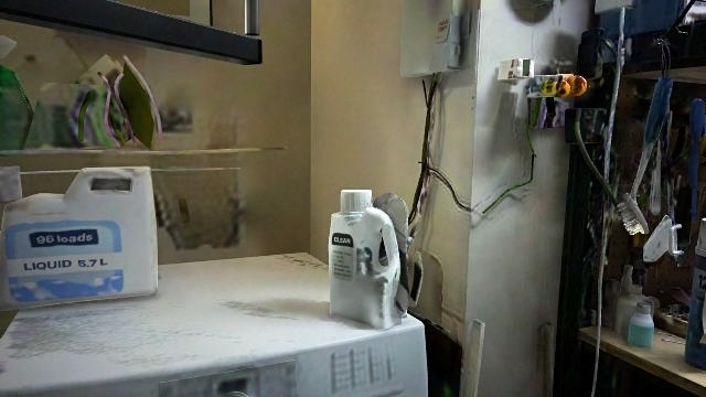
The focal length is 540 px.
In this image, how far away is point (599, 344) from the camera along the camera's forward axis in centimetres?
103.7

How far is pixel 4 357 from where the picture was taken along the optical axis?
31.30 inches

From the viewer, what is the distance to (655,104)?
0.884 metres

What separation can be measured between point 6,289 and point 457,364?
2.859 feet

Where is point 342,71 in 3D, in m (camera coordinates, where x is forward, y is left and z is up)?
(1.507, 0.030, 0.359)

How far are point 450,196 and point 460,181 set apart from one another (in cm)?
4.5

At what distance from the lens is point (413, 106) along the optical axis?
1176 millimetres

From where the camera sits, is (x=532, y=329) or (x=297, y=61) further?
(x=297, y=61)

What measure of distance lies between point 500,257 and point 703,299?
0.341 metres

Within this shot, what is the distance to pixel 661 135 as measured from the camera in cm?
114.3

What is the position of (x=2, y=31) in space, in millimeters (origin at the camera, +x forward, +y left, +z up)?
(1368, 895, 427)

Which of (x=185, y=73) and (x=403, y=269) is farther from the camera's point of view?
(x=185, y=73)

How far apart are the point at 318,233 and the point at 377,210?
2.715ft

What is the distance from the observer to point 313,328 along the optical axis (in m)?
0.916

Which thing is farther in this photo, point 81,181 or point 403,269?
point 81,181

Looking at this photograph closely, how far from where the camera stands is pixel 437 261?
1.116 m

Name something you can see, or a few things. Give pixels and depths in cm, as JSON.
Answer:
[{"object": "small bottle", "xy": [642, 330], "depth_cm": 99.0}, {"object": "white angular utensil", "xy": [653, 253], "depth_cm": 91.1}, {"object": "large white jug", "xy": [100, 228], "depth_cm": 104.8}, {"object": "white detergent jug", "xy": [385, 298], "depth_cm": 90.0}]

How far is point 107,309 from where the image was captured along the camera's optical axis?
3.365ft
